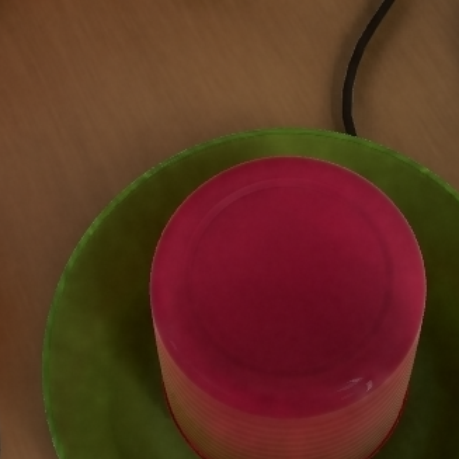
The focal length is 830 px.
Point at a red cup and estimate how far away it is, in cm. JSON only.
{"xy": [306, 282], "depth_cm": 16.7}
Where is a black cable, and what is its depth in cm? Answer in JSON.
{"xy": [357, 55], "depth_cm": 27.0}
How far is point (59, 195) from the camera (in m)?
0.264
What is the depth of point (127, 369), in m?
0.242
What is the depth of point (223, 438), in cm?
19.1
